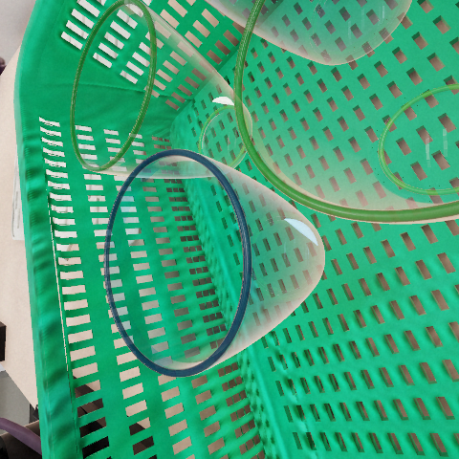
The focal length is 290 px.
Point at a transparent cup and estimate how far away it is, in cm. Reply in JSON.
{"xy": [211, 280], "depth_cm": 15.1}
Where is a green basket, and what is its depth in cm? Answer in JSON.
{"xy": [39, 89], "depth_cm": 18.0}
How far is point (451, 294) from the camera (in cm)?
10.7
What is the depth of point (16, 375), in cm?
48.0
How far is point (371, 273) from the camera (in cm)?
12.6
